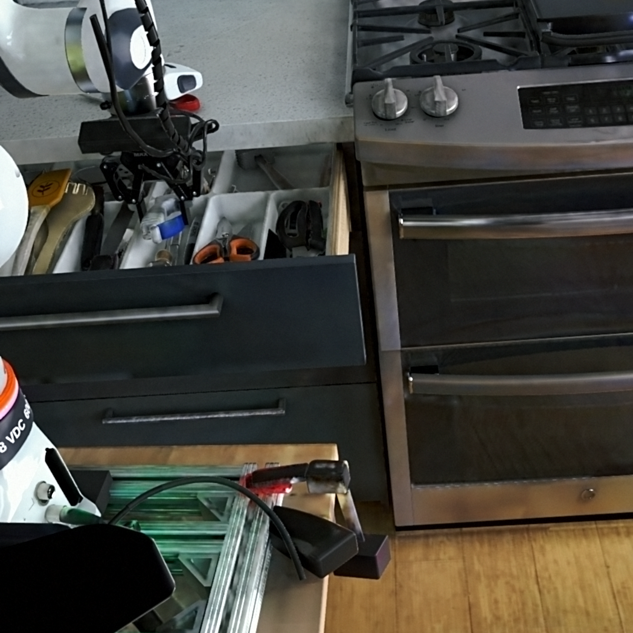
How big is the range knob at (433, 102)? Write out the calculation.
Physical span ≈ 5.2 cm
Endpoints: (423, 112), (449, 88)
Span in pixels = sqrt((449 - 423)^2 + (112 - 88)^2) = 35 px
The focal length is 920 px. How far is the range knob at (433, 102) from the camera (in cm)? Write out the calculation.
Depth = focal length * physical span / span in pixels = 920 * 5.2 / 35 = 136.7 cm
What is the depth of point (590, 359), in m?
1.571
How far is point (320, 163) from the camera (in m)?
1.553
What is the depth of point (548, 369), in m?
1.584
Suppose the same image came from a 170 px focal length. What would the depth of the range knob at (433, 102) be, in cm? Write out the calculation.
Depth = focal length * physical span / span in pixels = 170 * 5.2 / 35 = 25.3 cm
